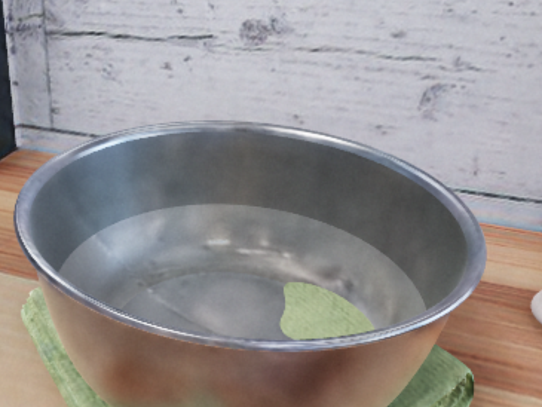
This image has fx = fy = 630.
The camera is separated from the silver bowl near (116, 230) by 21 cm.
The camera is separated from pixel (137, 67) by 30 cm.
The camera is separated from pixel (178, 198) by 23 cm.
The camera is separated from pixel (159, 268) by 22 cm.
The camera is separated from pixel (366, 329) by 20 cm.
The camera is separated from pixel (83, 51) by 30 cm.
